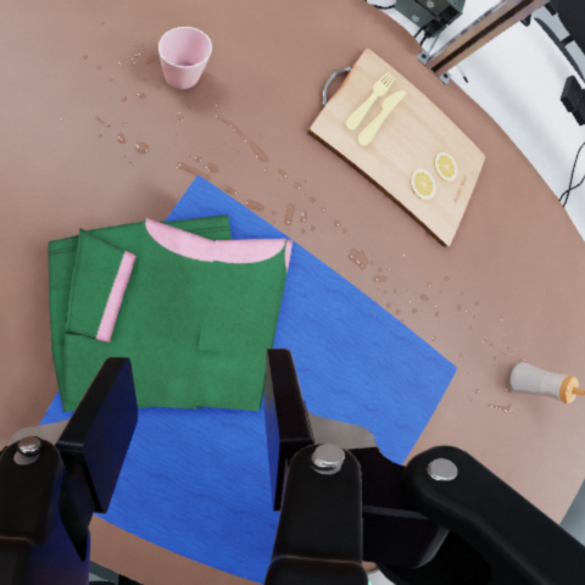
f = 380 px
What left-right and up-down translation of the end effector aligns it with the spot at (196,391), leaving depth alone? Correction is 1.5in to the left and 7.7in down.
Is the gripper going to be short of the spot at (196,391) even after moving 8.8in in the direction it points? Yes.
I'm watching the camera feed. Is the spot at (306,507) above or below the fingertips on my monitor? The spot at (306,507) appears below the fingertips in the frame.
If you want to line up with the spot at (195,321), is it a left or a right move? left
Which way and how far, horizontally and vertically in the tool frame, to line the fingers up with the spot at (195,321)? It's 1.5in to the left and 4.6in down.
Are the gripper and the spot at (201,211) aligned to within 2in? Yes.
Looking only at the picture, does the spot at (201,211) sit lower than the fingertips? No.
